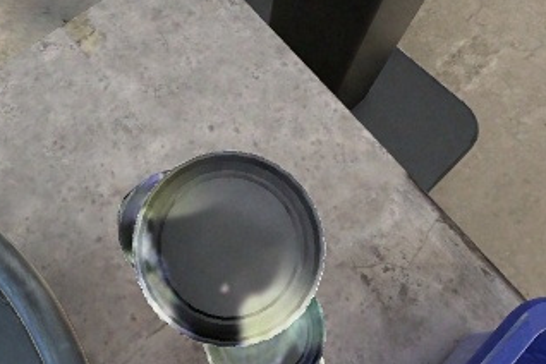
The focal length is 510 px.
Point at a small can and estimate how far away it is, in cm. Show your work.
Position in the image: (201, 220)
Opposite edges: (229, 151), (229, 346)
Span in pixels = 346 - 151 = 195 px
Physical span ~ 5.1 cm
Distance = focal length * physical span / span in pixels = 510 * 5.1 / 195 = 13.3 cm
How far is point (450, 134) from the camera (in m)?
1.002
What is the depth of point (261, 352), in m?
0.207
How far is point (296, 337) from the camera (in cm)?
21.0
